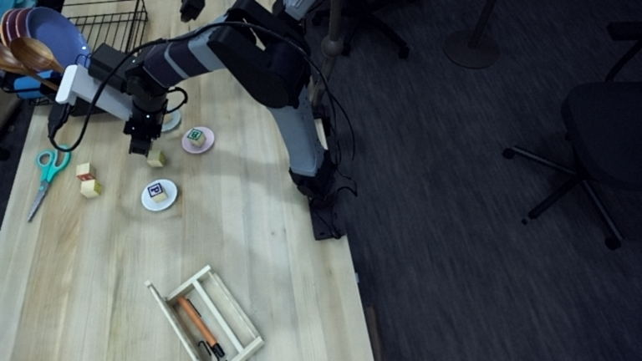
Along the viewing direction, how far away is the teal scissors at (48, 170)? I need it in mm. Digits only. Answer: 865
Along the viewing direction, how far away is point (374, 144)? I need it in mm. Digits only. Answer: 1920
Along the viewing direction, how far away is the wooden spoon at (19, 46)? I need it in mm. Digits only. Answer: 791
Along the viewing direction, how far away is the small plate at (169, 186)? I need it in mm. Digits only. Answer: 841
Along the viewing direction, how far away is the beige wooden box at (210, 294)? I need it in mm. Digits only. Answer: 714
